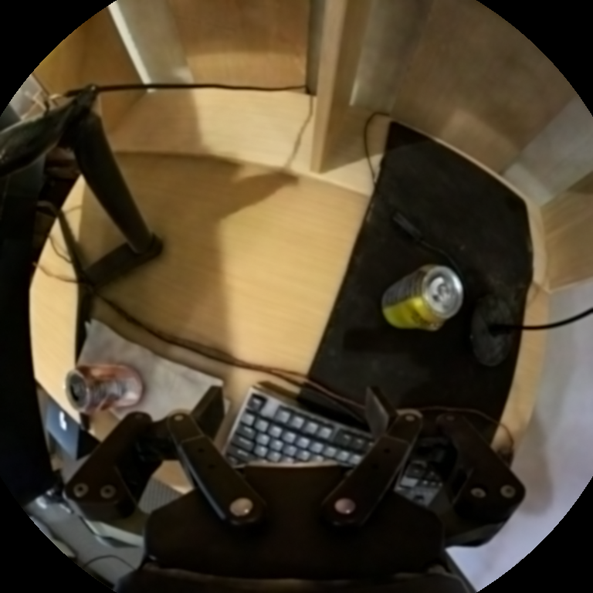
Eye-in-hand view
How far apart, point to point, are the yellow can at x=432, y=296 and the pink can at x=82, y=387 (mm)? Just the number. 413
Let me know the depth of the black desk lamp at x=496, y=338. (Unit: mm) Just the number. 305
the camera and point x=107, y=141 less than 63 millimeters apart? no
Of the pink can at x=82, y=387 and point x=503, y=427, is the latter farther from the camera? yes
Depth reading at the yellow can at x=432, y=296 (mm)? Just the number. 219
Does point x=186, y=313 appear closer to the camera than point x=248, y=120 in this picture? yes
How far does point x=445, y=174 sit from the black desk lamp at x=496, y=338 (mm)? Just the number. 321
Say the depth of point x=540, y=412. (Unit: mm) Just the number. 438
